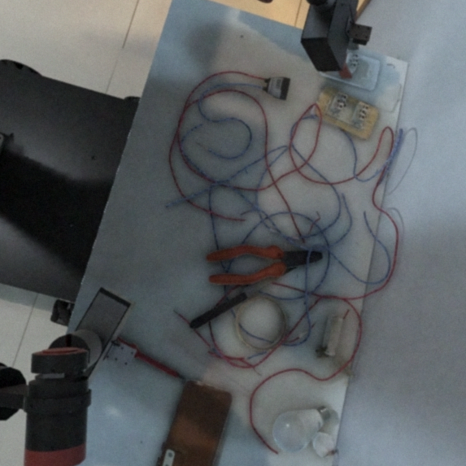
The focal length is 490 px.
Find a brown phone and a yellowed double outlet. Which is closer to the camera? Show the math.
Brown phone: at (201, 442), depth ≈ 74.8 cm
Yellowed double outlet: at (353, 112), depth ≈ 88.8 cm
Depths: 74.8 < 88.8
Closer to the camera: brown phone
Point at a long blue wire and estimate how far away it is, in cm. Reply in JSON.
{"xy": [328, 248], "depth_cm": 82.9}
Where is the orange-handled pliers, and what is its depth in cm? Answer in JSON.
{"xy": [295, 257], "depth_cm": 82.0}
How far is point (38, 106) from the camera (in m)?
1.308
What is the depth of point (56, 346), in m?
0.496
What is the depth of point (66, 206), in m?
1.264
